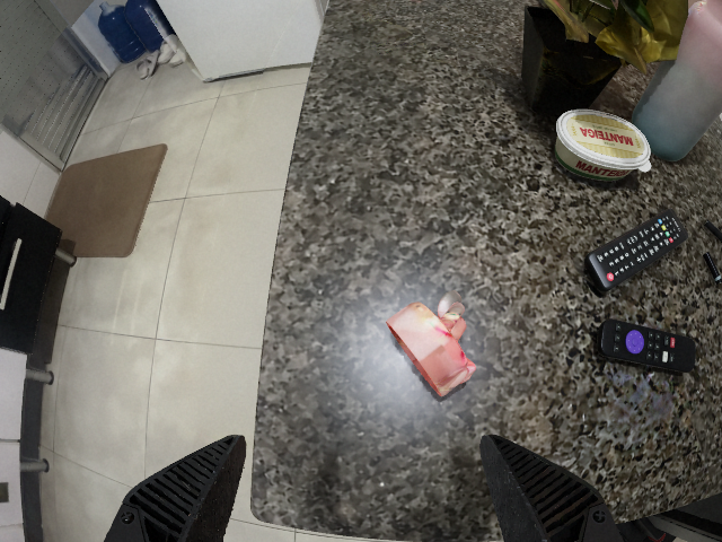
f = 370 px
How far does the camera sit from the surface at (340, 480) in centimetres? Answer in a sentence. It's roughly 31.5 centimeters from the lens.
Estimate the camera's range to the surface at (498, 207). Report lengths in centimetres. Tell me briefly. Somewhere near 38.6 centimeters.
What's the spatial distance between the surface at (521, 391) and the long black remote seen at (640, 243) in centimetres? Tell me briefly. Somewhere around 21.3 centimeters.
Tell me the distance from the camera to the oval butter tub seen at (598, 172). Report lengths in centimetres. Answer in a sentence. The depth is 35.9 centimeters.
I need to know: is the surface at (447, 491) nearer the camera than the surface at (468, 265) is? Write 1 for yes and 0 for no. 1
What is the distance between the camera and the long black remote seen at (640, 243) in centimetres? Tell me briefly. Looks like 32.5 centimeters.
